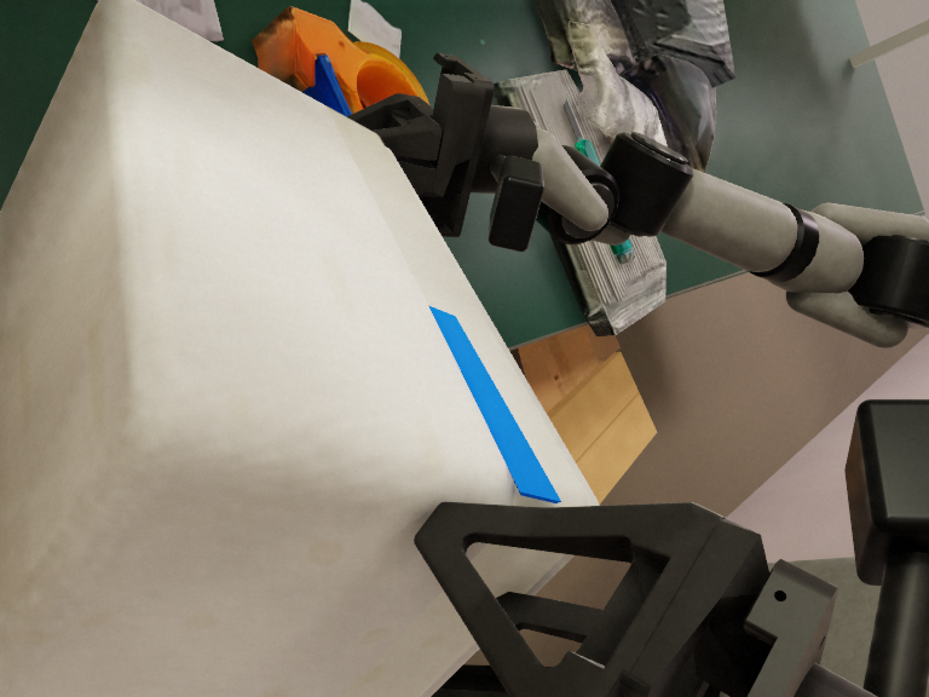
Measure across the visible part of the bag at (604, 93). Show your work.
Real size ~ 6.6 cm
Endpoints: (580, 114), (624, 78)
Apparent size = sqrt((624 - 580)**2 + (114 - 78)**2) = 57 px
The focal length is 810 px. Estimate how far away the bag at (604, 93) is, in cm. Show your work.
Distance from the camera = focal length * real size / apparent size = 810 * 6.6 / 57 = 93.8 cm
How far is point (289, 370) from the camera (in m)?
0.218
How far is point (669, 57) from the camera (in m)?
1.059
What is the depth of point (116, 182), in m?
0.253
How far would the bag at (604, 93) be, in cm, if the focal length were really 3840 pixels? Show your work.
Distance from the camera = focal length * real size / apparent size = 3840 * 6.6 / 57 = 444.6 cm
